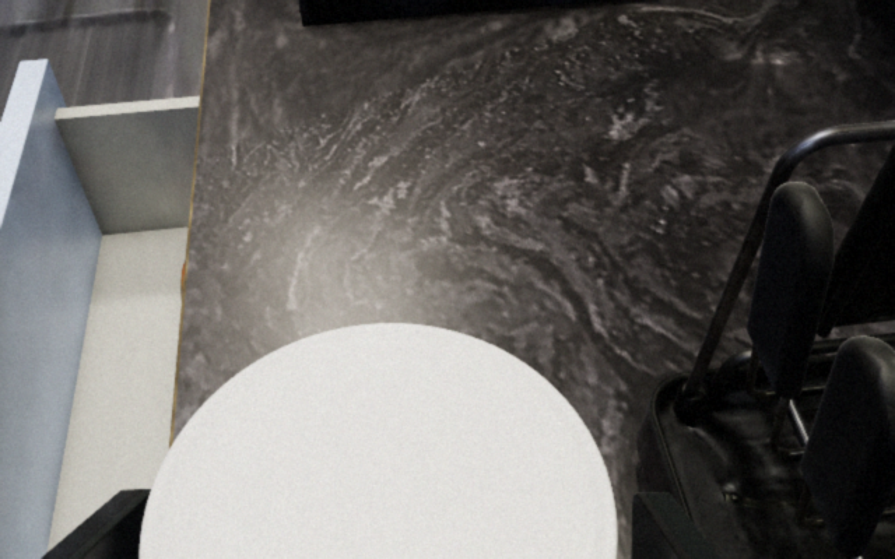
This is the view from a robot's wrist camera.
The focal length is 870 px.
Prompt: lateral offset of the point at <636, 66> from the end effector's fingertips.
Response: right 12 cm

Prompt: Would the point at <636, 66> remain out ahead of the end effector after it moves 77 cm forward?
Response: no

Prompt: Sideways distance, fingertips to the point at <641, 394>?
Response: right 9 cm

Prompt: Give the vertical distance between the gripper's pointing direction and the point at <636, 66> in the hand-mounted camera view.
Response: up 15 cm

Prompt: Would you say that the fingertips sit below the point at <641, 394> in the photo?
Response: yes

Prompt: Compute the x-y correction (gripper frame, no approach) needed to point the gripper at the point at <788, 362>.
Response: right 10 cm; up 2 cm

